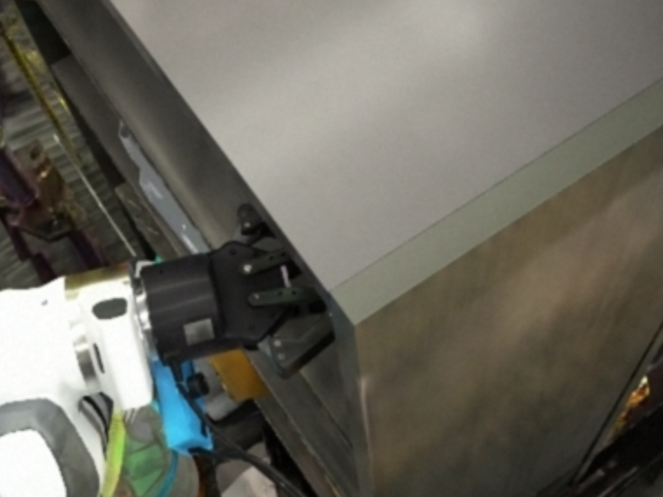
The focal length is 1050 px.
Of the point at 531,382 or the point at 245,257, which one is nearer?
the point at 245,257

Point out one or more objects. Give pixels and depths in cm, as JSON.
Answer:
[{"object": "trophy", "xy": [49, 225], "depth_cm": 233.6}]

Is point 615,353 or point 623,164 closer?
point 623,164

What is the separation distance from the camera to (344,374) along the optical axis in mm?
717

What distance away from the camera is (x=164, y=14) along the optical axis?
2.277 ft

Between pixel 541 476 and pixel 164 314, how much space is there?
37.93 inches

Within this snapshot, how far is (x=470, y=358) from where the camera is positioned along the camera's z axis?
794mm

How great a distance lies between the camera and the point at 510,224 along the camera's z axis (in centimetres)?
61.3

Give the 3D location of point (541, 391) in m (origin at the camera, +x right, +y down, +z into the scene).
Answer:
(0.208, 0.142, 1.051)

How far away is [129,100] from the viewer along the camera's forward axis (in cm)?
110.9

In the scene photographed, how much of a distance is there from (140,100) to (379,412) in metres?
0.50

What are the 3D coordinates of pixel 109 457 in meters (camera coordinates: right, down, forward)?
(-0.459, 0.432, 2.162)

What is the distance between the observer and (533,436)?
48.35 inches

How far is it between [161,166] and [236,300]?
0.36 metres

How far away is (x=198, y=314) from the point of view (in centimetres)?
72.7

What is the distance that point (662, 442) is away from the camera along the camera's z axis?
5.392 ft

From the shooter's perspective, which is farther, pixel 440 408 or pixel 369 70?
pixel 440 408

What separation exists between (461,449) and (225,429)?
1.07 m
